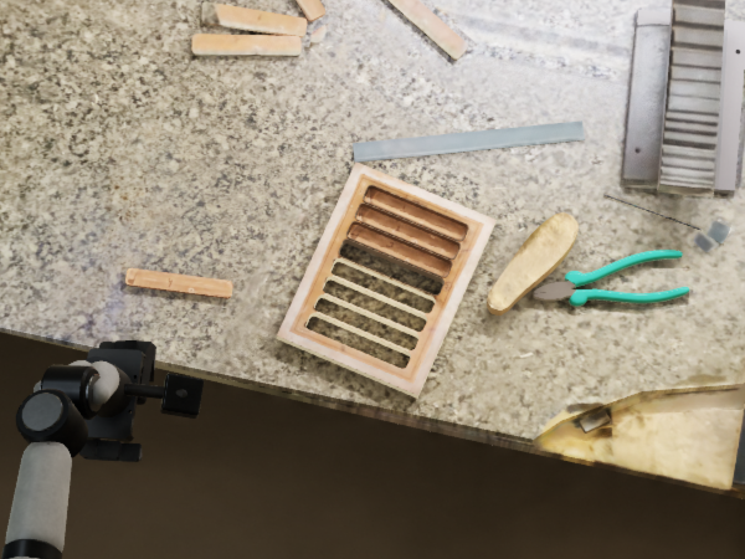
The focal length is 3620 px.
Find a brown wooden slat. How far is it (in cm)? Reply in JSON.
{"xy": [217, 292], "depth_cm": 422.8}
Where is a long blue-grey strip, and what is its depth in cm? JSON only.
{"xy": [520, 137], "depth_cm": 426.9}
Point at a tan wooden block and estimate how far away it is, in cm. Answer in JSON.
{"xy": [548, 240], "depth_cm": 421.3}
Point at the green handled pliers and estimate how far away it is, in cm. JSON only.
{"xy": [575, 295], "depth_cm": 420.7}
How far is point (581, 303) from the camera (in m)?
4.207
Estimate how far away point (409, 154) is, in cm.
426.8
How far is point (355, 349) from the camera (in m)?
4.197
